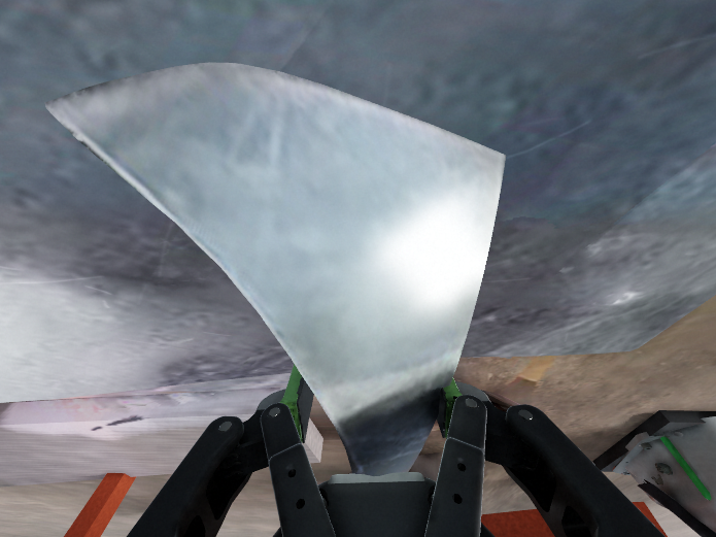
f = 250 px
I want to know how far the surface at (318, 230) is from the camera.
The camera is 3.5 in from the surface at (318, 230).
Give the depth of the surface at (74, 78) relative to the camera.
It's about 6.6 in away.
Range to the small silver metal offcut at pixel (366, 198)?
Roughly 3.7 in.
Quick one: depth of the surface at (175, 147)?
Looks like 3.3 in.
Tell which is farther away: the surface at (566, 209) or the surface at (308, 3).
The surface at (566, 209), I'd say.
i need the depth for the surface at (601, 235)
I'd estimate 8.4 in.
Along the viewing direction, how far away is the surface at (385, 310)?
It's about 3.8 in away.
